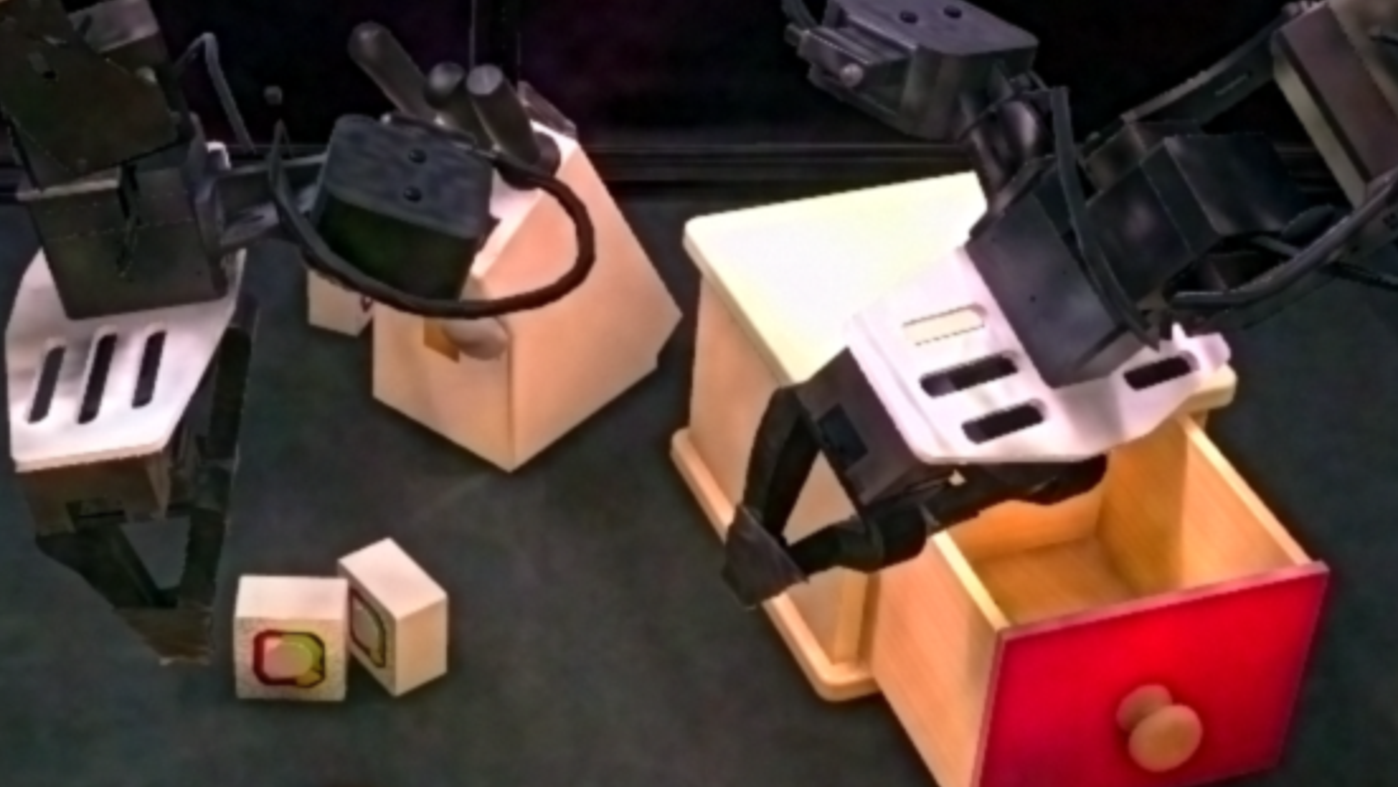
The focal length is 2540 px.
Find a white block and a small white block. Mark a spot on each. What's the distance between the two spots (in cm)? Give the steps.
White block: at (391, 615), depth ≈ 85.9 cm
Small white block: at (303, 615), depth ≈ 85.5 cm
Difference in the image plane ≈ 3.0 cm
Depth difference = 85.9 − 85.5 = 0.4 cm
Straight-line distance = √(difference in the image plane² + depth difference²) = √(3.0² + 0.4²) = 3.0 cm
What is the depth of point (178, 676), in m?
0.88
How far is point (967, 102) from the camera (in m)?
0.68
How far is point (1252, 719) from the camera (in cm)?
83.9
